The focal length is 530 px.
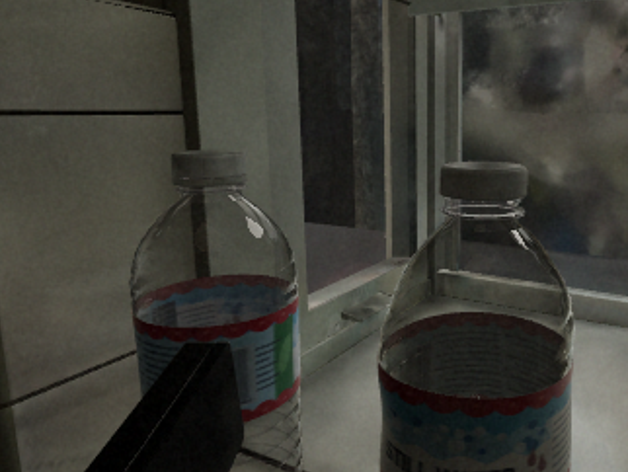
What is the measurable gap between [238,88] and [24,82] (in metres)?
0.116

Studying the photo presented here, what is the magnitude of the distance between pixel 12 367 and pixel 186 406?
0.800 ft

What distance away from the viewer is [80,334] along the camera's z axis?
0.318 metres

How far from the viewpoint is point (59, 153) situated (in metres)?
0.296

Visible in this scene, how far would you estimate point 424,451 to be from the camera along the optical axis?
0.158 meters

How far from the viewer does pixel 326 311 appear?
468 millimetres

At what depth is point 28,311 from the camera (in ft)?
0.975

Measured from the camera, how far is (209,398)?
9.2cm

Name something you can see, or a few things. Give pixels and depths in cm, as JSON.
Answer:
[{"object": "clear plastic bottle", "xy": [474, 309], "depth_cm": 14.4}]

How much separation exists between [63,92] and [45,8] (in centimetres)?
3.9

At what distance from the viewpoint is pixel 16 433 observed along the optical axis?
0.302 m

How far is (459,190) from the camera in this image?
0.502ft

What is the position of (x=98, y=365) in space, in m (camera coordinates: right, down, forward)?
(-0.107, 0.068, 0.328)

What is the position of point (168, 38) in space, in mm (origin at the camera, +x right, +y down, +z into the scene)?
(-76, -115, 330)
